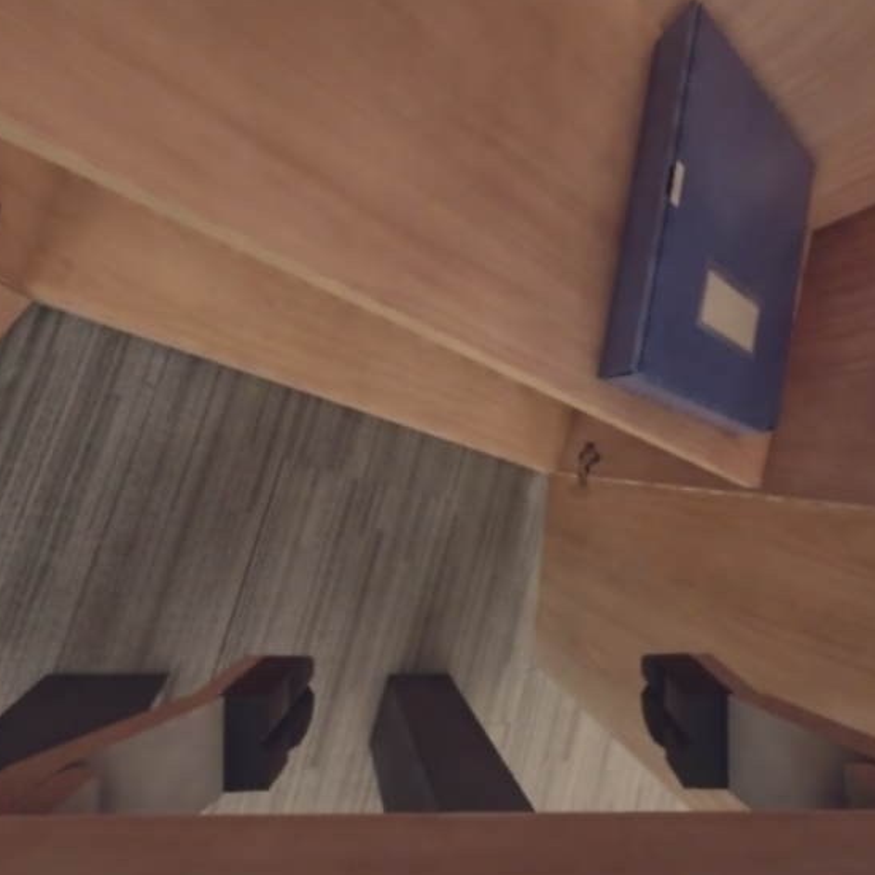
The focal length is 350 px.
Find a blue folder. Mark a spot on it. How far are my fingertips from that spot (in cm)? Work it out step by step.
Where the fingertips would meet: at (478, 680), depth: about 8.4 cm
Blue folder: at (731, 307), depth: about 33.2 cm
Ahead = object depth - fingertip depth = 33.2 - 8.4 = 24.8 cm
Right of the fingertips: about 23.4 cm
Down from the fingertips: about -20.0 cm
Total distance = sqrt(ahead^2 + right^2 + down^2) = sqrt(24.8^2 + 23.4^2 + (-20.0)^2) = 39.5 cm
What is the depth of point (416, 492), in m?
0.735
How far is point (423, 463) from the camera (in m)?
0.740
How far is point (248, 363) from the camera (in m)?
0.531
